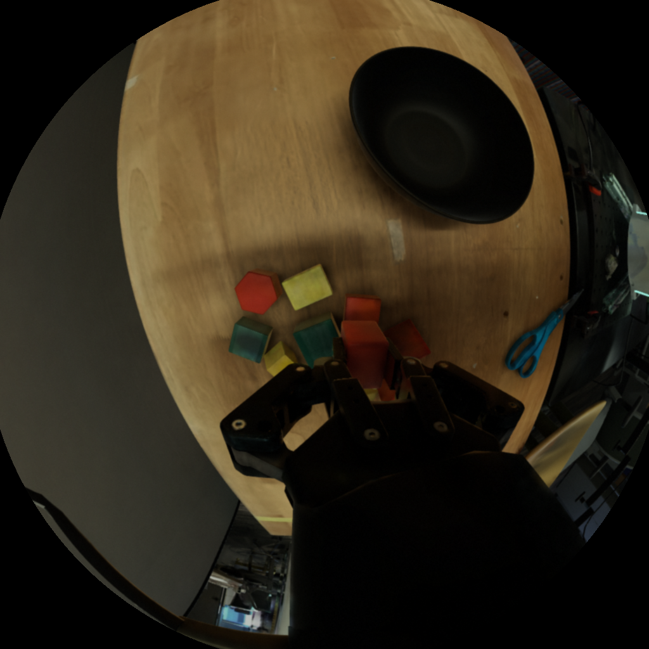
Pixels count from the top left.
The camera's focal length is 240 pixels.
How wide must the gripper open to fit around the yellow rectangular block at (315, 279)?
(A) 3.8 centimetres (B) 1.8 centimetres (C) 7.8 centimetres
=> A
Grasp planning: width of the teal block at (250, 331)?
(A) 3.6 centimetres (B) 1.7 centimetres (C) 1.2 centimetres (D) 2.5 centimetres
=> A
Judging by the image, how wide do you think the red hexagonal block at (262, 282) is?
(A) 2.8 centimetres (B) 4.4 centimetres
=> B
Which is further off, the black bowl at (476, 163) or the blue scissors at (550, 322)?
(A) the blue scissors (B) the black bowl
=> A
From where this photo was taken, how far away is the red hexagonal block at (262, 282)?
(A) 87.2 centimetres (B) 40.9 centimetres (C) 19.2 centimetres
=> C
